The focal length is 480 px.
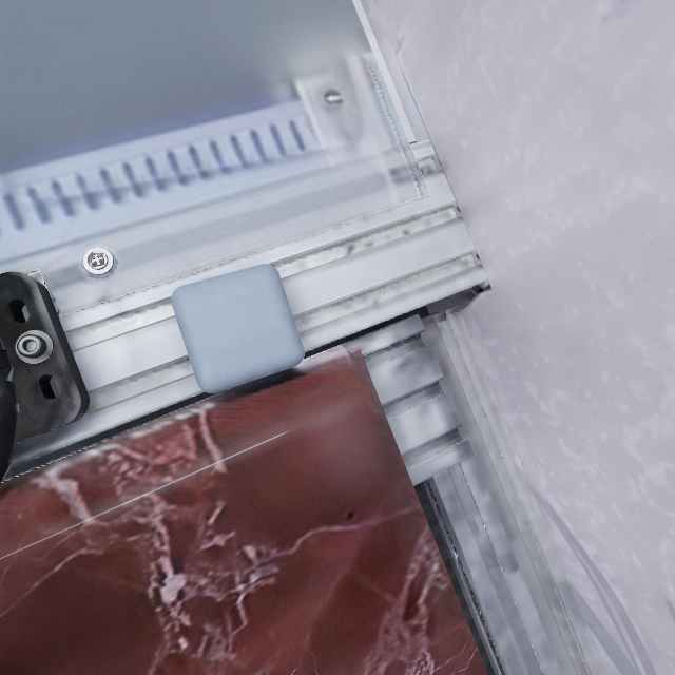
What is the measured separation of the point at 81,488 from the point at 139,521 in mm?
30

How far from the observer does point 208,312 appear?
21.7 cm

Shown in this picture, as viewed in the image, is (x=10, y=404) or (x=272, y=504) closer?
(x=10, y=404)

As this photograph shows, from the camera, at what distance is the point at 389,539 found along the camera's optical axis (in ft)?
0.833

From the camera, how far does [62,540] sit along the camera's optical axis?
0.716 ft

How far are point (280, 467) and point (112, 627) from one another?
0.102 meters

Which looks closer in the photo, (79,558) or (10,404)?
(10,404)

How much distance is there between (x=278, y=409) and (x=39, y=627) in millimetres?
141

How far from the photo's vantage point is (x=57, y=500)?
8.63 inches

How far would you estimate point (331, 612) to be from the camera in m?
0.243

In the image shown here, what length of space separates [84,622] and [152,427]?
0.090 metres

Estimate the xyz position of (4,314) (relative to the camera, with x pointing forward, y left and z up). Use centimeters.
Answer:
(20.5, 14.2, 1.0)

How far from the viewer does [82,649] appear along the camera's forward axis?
21.6 centimetres

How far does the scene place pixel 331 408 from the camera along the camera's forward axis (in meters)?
0.253

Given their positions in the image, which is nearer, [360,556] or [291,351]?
[291,351]

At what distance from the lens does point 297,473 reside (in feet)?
0.807

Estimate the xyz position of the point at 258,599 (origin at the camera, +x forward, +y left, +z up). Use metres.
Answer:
(0.236, 0.038, -0.128)
